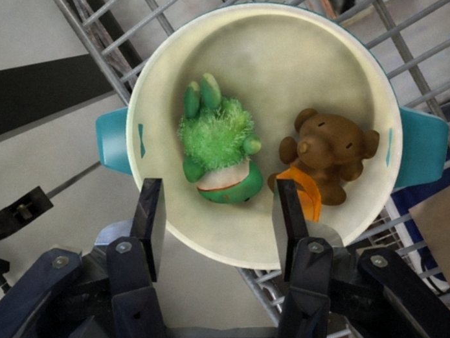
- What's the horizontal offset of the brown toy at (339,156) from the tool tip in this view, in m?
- Right 0.062 m
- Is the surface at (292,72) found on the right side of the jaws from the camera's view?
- Yes
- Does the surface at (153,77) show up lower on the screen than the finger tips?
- No
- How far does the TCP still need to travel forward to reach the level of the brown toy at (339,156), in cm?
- 3.6 cm
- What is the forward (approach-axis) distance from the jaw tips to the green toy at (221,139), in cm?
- 4.6 cm
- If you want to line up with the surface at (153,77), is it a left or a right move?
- Left
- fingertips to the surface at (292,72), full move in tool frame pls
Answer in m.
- Right 0.041 m, up 0.029 m, forward 0.075 m
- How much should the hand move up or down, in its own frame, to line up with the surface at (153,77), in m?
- Up 0.036 m
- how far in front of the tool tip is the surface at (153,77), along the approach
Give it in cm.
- 4.5 cm
